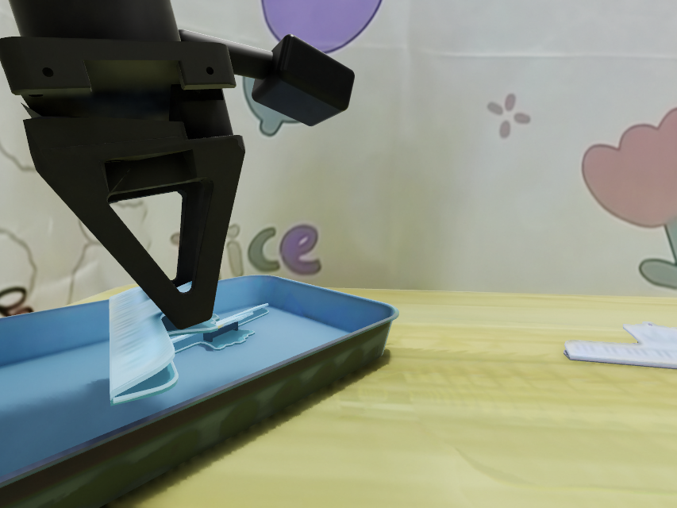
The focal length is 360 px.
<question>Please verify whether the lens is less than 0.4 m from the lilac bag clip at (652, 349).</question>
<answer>yes</answer>
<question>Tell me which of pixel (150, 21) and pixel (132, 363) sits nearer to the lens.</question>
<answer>pixel (132, 363)</answer>
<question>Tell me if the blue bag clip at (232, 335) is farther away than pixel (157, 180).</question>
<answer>yes</answer>
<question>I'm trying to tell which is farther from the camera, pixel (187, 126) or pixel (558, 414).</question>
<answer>pixel (558, 414)</answer>
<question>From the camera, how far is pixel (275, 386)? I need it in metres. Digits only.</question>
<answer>0.184</answer>
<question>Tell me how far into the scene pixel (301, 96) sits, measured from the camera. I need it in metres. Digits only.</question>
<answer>0.183</answer>
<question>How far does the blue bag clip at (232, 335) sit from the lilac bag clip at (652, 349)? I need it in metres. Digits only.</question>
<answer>0.318</answer>
